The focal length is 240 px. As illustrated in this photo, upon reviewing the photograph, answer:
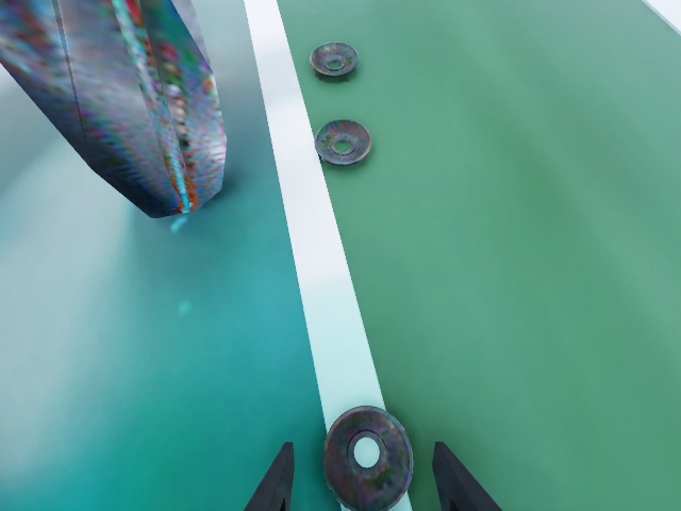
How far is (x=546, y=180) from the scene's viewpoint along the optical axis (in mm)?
162

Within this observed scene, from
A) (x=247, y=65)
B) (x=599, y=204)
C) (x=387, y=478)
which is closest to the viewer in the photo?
(x=387, y=478)

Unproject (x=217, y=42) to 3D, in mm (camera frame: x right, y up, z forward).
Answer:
(-110, 192, 218)

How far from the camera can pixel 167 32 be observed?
0.272ft

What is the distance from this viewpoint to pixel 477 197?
0.16m

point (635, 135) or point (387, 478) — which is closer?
point (387, 478)

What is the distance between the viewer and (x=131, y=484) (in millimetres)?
114

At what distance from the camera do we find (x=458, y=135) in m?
0.18

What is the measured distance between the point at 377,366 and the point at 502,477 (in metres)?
0.07

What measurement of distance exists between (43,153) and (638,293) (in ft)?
1.33

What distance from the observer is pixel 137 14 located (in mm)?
74

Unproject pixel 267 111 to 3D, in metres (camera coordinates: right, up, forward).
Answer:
(-0.056, 0.112, 0.187)

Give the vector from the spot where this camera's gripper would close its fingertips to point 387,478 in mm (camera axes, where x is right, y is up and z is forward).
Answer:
(12, -23, 14)

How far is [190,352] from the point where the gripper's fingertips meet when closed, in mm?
101

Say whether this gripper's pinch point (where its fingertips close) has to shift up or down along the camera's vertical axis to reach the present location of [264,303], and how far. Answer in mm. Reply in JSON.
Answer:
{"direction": "up", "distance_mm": 50}

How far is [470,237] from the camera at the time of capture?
0.492 feet

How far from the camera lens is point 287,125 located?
0.18 m

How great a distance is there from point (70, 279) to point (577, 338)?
0.29 metres

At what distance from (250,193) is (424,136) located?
0.13m

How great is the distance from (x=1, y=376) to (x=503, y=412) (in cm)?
26.3

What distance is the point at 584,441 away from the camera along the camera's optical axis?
0.11 meters

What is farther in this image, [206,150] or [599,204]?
[599,204]

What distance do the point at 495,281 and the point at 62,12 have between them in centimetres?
20.4

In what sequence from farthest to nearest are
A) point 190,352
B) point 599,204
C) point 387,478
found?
point 599,204 > point 190,352 > point 387,478

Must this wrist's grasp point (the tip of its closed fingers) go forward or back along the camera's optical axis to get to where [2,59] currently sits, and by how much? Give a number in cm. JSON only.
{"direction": "back", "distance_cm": 1.8}

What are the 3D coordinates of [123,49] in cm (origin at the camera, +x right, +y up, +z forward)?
(-7.3, 7.0, 8.2)
